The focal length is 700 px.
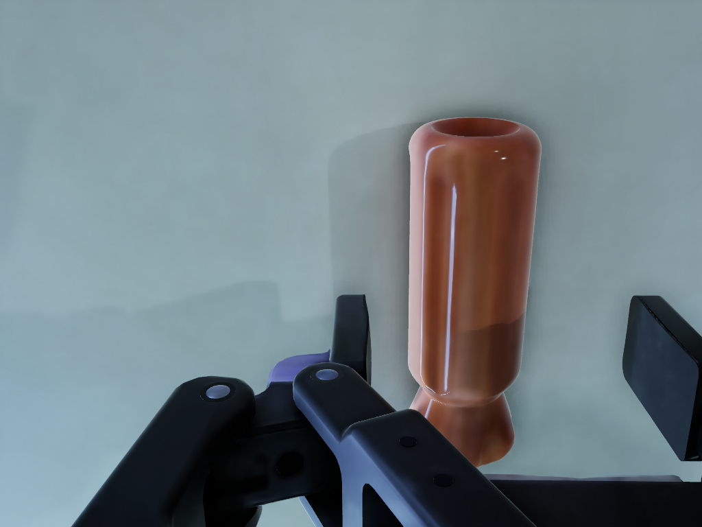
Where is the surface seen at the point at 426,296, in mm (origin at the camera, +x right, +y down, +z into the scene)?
(18, 8, 167)

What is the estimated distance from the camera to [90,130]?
0.591 ft

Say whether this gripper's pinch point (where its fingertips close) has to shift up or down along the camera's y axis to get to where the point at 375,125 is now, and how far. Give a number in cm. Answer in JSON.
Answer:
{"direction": "up", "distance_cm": 4.9}

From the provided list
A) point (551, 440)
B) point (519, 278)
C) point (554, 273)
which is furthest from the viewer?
point (551, 440)

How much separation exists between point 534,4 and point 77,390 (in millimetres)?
167

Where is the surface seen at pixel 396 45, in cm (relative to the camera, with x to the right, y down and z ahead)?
(1.1, -5.3, 16.9)

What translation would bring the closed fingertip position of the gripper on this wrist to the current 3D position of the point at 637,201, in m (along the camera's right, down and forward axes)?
(0.039, -0.030, 0.008)

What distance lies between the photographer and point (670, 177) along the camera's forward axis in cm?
17.9

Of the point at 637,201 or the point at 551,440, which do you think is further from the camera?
the point at 551,440

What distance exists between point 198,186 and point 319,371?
81 millimetres

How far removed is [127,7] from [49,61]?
0.025m

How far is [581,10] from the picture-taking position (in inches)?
6.48

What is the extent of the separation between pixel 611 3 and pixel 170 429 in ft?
0.446

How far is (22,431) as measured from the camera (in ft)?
0.716

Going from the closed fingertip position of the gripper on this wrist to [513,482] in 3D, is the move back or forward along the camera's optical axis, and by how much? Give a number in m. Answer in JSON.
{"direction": "back", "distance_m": 0.075}

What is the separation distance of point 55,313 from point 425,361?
10.7cm

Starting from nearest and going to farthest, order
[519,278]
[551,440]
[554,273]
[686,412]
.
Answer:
[686,412] < [519,278] < [554,273] < [551,440]

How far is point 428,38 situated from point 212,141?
0.196 feet

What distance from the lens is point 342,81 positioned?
173 millimetres

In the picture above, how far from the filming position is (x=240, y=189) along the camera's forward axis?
0.606 feet

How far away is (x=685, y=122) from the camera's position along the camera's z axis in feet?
0.571

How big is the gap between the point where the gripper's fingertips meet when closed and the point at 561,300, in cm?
3.0

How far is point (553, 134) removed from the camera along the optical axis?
0.176 m

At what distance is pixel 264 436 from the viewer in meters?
0.118

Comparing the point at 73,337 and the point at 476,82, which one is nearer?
the point at 476,82

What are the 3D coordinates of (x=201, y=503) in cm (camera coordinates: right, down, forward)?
(-2.2, 3.5, 10.2)
